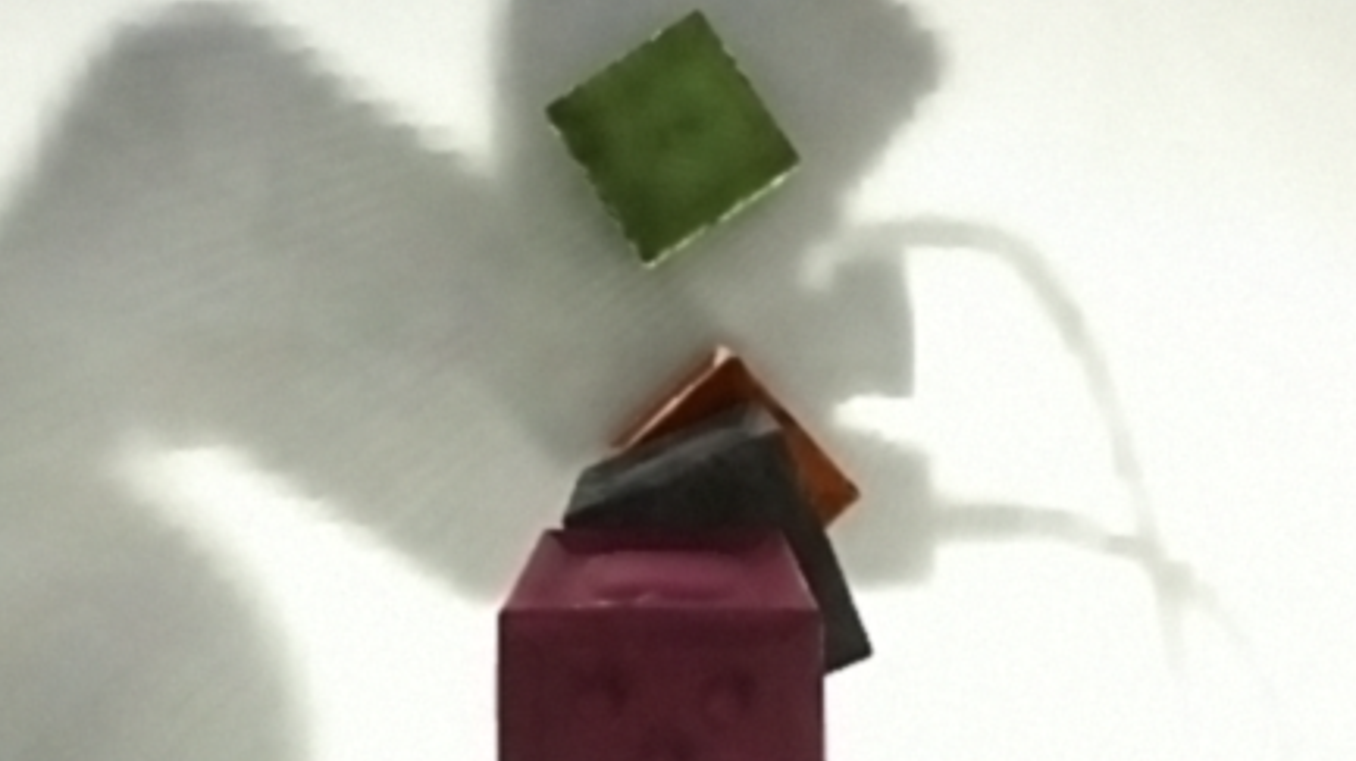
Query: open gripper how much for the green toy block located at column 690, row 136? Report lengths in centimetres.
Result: about 5.3 centimetres
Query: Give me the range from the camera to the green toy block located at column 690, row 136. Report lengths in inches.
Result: about 10.6 inches
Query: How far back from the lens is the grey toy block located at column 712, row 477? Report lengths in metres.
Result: about 0.209 metres
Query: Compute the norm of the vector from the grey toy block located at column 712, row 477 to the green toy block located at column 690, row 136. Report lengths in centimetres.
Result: about 10.3 centimetres
